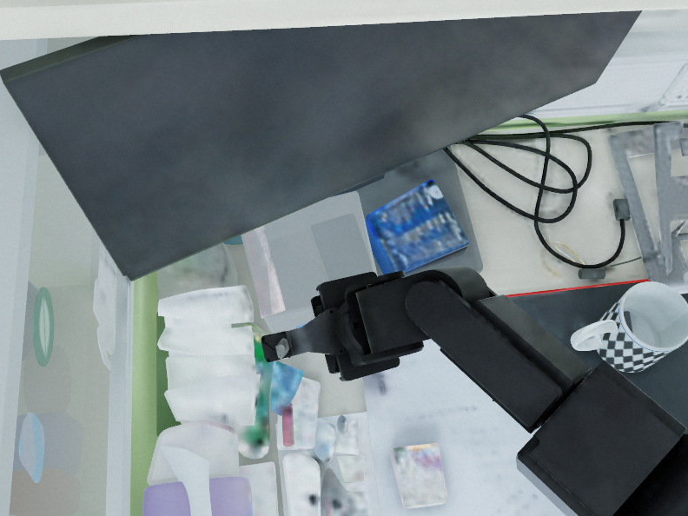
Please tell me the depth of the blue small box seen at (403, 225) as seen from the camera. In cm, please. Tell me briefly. Depth: 86.5 cm.
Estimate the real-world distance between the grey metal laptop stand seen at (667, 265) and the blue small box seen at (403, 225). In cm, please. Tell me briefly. Around 33.3 cm, point to point.
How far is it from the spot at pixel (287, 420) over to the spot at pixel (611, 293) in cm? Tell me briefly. approx 42.0 cm
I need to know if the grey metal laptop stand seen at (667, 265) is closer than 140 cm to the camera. yes
